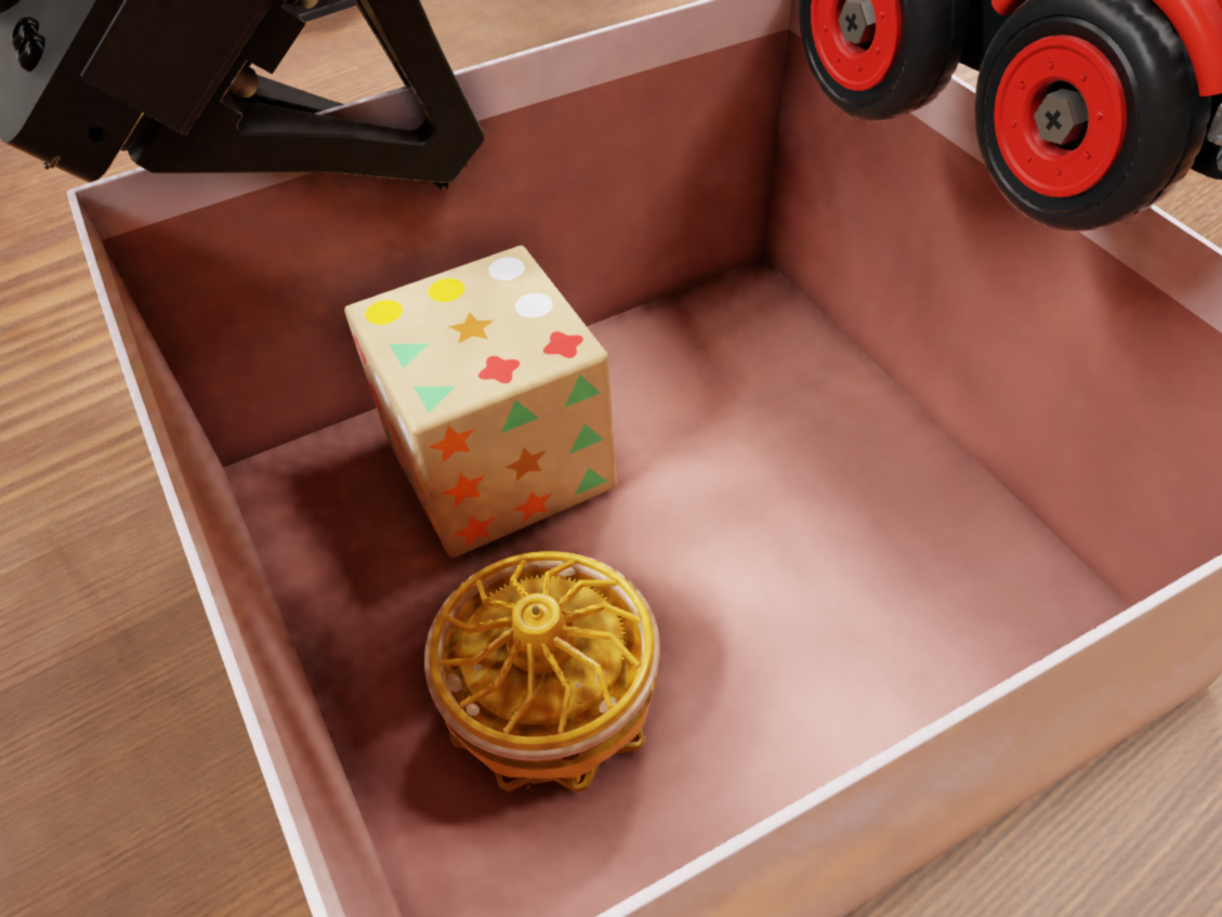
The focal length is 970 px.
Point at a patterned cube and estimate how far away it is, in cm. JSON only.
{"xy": [490, 336], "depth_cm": 23.3}
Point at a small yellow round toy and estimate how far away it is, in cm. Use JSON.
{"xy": [524, 688], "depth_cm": 20.4}
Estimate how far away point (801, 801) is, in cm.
12.1
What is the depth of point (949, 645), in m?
0.235
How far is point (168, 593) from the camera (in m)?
0.254
